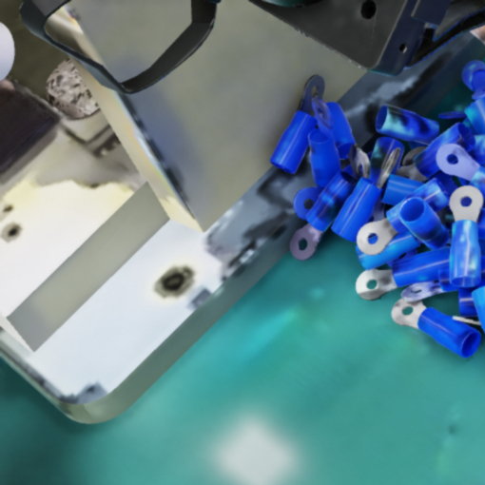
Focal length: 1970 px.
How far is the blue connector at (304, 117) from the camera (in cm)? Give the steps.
True span ≈ 4.2 cm
Endpoints: (281, 169), (323, 79)
Apparent span = √((323 − 281)² + (169 − 79)²) = 99 px
Depth = focal length × true span ÷ apparent span = 1970 × 4.2 ÷ 99 = 83.6 cm
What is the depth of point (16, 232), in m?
0.836
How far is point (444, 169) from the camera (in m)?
0.805
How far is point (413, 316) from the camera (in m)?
0.800
